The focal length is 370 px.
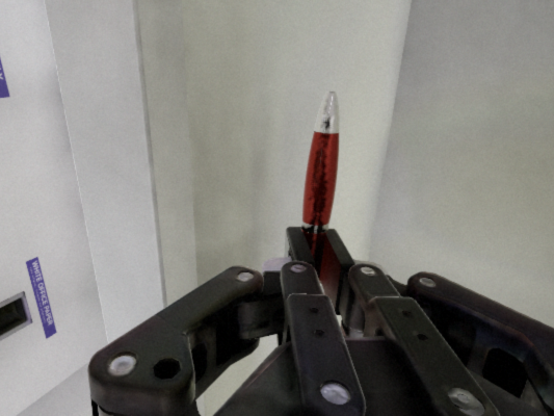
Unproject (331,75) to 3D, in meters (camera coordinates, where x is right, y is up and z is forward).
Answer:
(0.031, 0.077, 0.216)

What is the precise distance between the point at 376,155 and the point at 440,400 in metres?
0.305

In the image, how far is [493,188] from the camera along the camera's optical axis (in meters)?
0.354

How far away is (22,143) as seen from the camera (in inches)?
22.76

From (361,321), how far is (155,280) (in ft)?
0.292

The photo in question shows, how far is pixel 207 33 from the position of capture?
0.119 metres

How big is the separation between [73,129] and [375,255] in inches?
14.12

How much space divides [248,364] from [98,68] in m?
0.168

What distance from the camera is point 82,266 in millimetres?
732

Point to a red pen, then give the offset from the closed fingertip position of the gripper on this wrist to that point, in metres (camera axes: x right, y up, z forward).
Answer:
(318, 180), offset (0.002, 0.029, -0.023)

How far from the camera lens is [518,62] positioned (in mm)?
314

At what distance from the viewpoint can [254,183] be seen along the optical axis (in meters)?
0.168

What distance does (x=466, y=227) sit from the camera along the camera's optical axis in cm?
37.8

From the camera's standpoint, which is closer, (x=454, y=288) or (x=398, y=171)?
(x=454, y=288)

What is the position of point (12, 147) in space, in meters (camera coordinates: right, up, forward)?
(-0.418, 0.096, 0.567)

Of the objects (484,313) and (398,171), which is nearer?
(484,313)

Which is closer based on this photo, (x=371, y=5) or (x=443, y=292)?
(x=443, y=292)

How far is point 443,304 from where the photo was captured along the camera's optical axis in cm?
11.7
